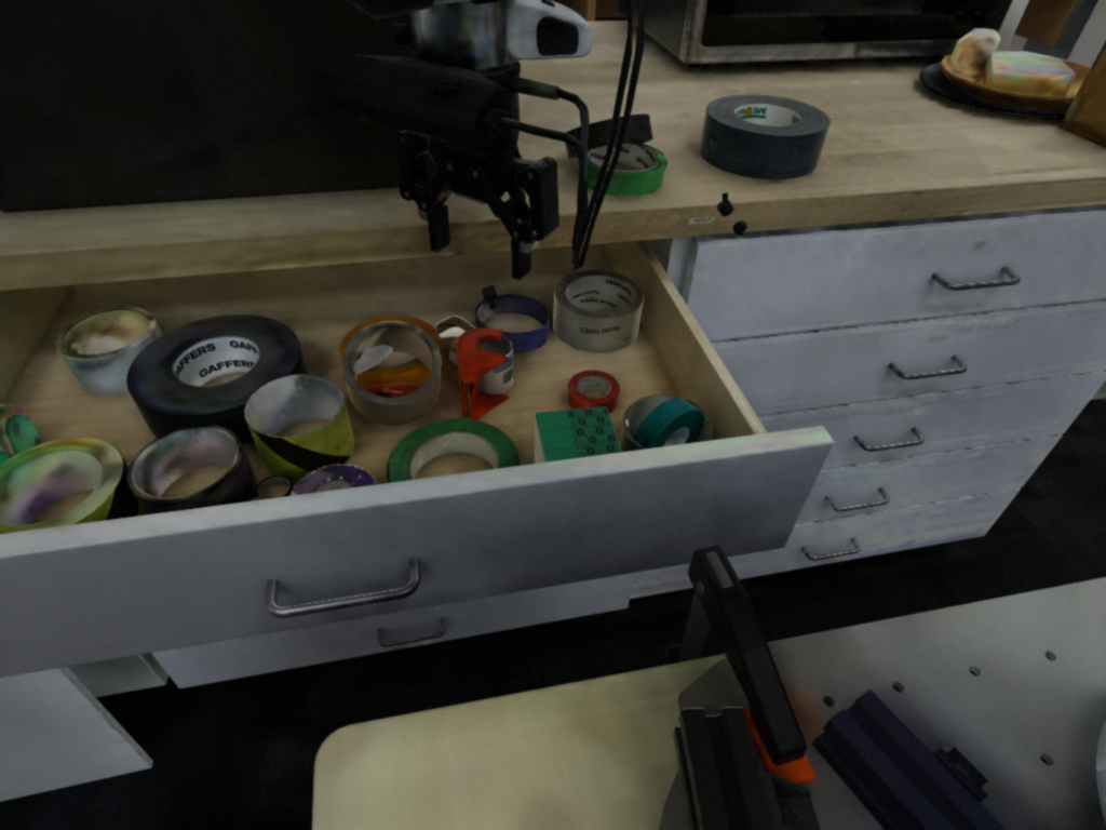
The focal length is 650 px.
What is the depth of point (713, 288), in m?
0.759
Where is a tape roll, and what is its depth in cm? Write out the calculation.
Location: (336, 443)
Opposite edges: (255, 443), (346, 406)
Apparent size = √((346 − 255)² + (443 − 406)²) = 98 px
Physical size ≈ 8.3 cm
Distance = focal length × physical size ÷ apparent size = 650 × 8.3 ÷ 98 = 55.1 cm
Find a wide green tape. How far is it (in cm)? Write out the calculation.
Location: (441, 439)
Opposite edges: (389, 454), (510, 438)
Apparent size = √((510 − 389)² + (454 − 438)²) = 122 px
Physical size ≈ 10.9 cm
Distance = focal length × physical size ÷ apparent size = 650 × 10.9 ÷ 122 = 58.1 cm
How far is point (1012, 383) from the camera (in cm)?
100.9
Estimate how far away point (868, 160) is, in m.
0.785
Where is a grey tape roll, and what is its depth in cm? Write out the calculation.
Location: (731, 129)
Opposite edges: (703, 126), (822, 146)
Apparent size = √((822 − 703)² + (146 − 126)²) = 121 px
Physical size ≈ 13.5 cm
Distance = focal length × physical size ÷ apparent size = 650 × 13.5 ÷ 121 = 72.5 cm
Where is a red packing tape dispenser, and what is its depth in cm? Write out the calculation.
Location: (485, 387)
Opposite edges: (483, 327), (489, 410)
Apparent size = √((489 − 483)² + (410 − 327)²) = 83 px
Physical size ≈ 8.7 cm
Distance = focal length × physical size ÷ apparent size = 650 × 8.7 ÷ 83 = 68.1 cm
